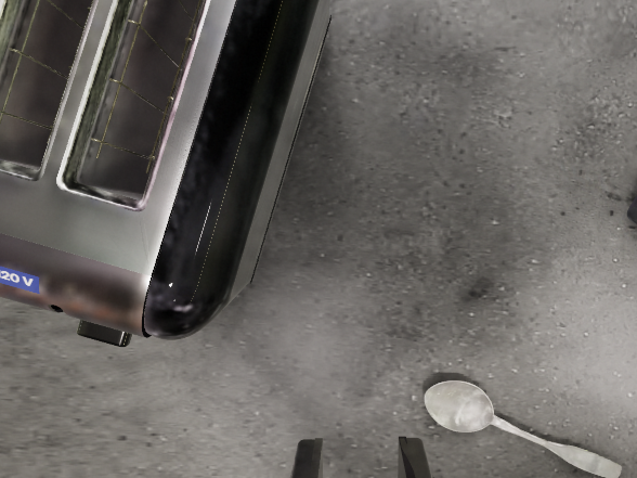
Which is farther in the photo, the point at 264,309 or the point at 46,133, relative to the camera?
the point at 264,309

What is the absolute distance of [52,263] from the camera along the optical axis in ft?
0.879

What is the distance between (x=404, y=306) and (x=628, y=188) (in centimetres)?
20.3

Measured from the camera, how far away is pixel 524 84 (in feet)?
1.468

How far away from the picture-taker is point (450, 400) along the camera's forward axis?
0.452 meters

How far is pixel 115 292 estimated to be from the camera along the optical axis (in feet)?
0.885

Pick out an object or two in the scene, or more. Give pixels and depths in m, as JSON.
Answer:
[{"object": "silver spoon", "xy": [449, 403], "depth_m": 0.452}]

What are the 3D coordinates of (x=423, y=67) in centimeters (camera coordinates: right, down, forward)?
(8.3, -13.5, 44.7)

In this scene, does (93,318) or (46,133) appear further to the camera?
(46,133)

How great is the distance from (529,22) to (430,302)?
0.236m

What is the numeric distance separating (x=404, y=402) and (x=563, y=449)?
12.7 centimetres

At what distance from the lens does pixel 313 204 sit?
1.484 feet

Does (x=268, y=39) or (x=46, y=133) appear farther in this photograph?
(x=46, y=133)

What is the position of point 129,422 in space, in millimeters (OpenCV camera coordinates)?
(-143, 139, 460)

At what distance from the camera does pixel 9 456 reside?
461 millimetres

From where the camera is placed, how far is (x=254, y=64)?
0.876 feet

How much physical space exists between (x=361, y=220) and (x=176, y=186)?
21.1 cm

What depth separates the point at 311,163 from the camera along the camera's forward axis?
0.451 m
